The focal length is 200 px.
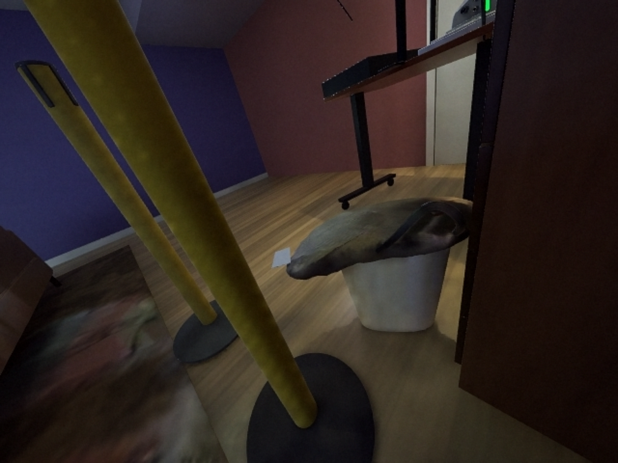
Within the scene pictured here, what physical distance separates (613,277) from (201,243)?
521 mm

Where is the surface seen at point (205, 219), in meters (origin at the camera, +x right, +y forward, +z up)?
(-0.133, 0.258, 0.016)

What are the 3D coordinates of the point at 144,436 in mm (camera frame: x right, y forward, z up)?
(-509, 621, -634)

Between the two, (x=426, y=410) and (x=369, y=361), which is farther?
(x=369, y=361)

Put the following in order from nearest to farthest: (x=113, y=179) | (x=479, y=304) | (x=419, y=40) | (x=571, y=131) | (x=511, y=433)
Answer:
(x=571, y=131), (x=479, y=304), (x=511, y=433), (x=113, y=179), (x=419, y=40)

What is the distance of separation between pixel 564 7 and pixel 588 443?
694 millimetres

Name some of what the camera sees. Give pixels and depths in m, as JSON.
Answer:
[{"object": "basket", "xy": [404, 264], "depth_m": 0.547}, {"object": "barrier post", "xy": [302, 423], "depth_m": 0.497}]

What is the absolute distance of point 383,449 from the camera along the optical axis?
47.5 centimetres

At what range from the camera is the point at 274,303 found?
0.983 metres

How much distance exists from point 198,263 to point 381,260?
450 millimetres

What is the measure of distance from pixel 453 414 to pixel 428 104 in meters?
2.336

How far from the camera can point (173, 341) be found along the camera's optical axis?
0.928 m

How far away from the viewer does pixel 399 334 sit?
0.698 m

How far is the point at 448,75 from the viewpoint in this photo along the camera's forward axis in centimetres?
174.9

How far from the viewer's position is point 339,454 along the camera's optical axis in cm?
46.1

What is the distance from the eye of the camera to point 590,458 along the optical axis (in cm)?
38.8

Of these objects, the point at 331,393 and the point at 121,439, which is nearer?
the point at 331,393

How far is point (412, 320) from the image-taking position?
2.179 feet
